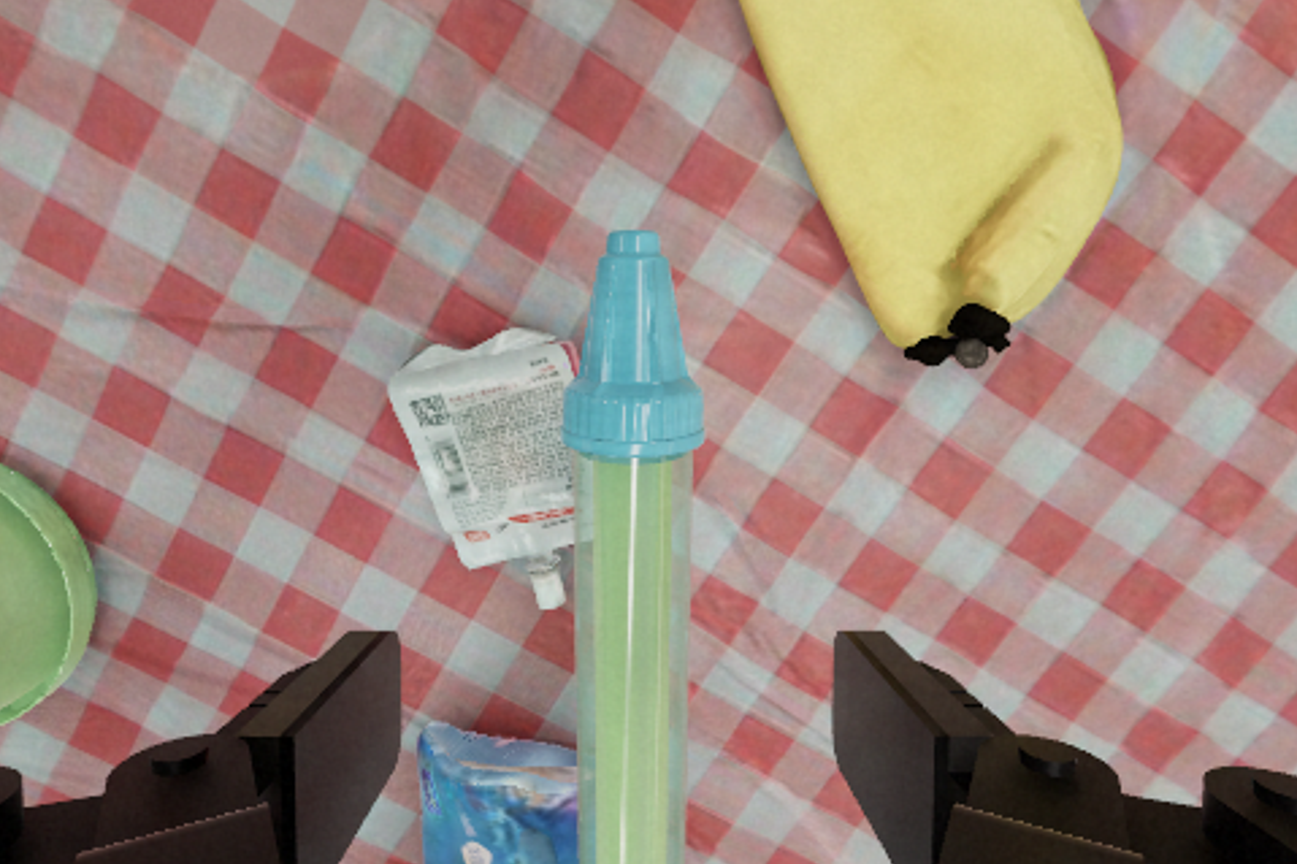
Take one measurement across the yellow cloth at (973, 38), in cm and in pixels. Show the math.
Physical size ≈ 13.4 cm
Edges: (766, 75), (1085, 19)
Size in the image = √((1085 - 766)² + (75 - 19)²) = 324 px
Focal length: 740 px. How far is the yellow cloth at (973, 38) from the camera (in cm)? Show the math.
Depth = focal length × physical size / size in the image = 740 × 13.4 / 324 = 30.6 cm
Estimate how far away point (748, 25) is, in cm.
32.1
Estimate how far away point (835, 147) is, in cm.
31.9
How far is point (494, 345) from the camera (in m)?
0.34
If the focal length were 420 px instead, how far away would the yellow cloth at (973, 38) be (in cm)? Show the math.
Depth = focal length × physical size / size in the image = 420 × 13.4 / 324 = 17.4 cm
